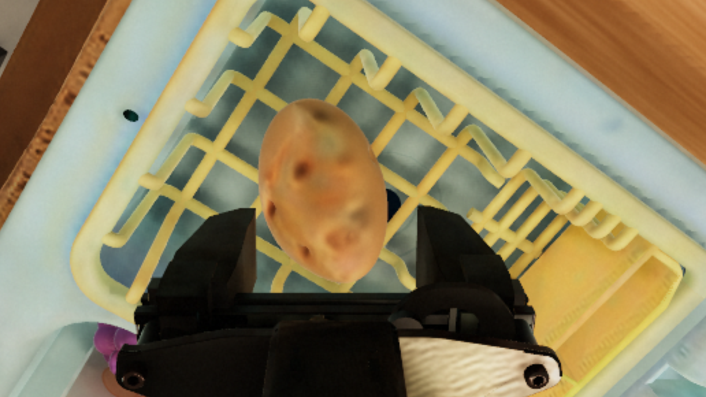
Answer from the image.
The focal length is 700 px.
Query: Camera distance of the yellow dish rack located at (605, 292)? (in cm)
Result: 23.5
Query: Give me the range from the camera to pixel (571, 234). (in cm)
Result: 26.5
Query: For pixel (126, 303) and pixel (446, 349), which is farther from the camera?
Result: pixel (126, 303)
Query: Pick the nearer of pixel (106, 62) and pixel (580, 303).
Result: pixel (106, 62)
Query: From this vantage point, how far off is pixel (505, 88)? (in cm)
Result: 21.2
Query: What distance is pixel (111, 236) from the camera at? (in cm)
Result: 22.1
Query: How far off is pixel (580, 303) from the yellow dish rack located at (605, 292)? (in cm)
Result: 1.0
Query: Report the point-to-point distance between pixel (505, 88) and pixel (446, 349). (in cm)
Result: 9.0
